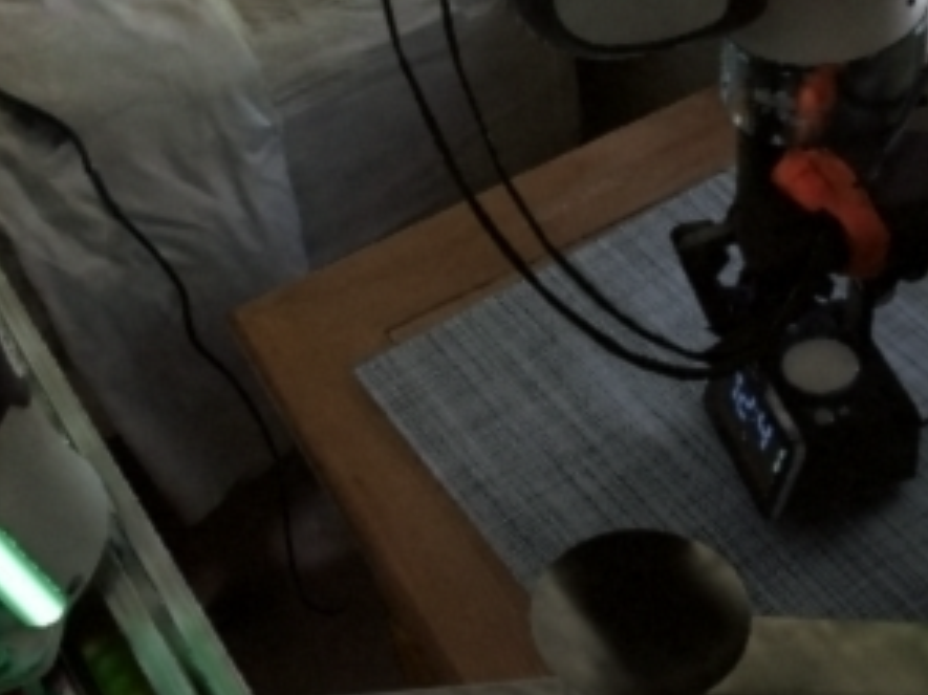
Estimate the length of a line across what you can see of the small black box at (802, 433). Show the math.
True size ≈ 10.2 cm
Edges: (739, 476), (896, 371)
Apparent size = √((896 - 739)² + (476 - 371)²) = 189 px
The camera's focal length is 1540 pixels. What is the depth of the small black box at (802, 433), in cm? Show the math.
Distance from the camera = focal length · true size / apparent size = 1540 · 10.2 / 189 = 83.1 cm
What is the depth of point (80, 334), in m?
1.252
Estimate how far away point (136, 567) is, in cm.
77.7
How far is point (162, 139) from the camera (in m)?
1.204
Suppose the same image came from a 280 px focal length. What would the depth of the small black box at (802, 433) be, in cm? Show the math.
Distance from the camera = focal length · true size / apparent size = 280 · 10.2 / 189 = 15.1 cm
